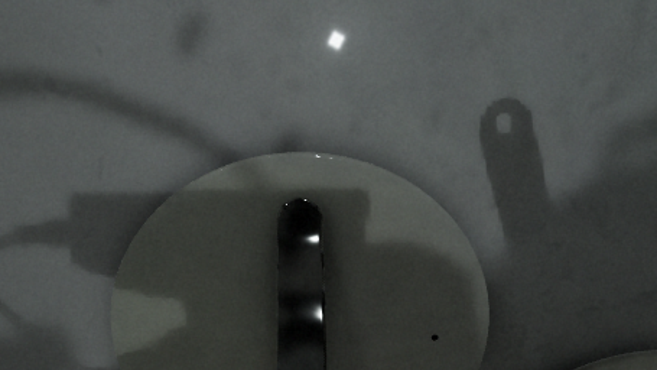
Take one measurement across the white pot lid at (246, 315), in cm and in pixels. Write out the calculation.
True span ≈ 19.8 cm
Edge pixels: (111, 315), (489, 315)
Span in the image = 489 - 111 = 378 px
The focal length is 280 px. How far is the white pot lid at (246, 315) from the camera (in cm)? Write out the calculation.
Depth = focal length · true span / span in the image = 280 · 19.8 / 378 = 14.7 cm
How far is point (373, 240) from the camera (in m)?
0.14
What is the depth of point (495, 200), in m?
0.15
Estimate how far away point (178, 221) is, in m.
0.13
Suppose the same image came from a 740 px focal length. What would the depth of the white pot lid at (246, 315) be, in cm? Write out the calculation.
Depth = focal length · true span / span in the image = 740 · 19.8 / 378 = 38.8 cm
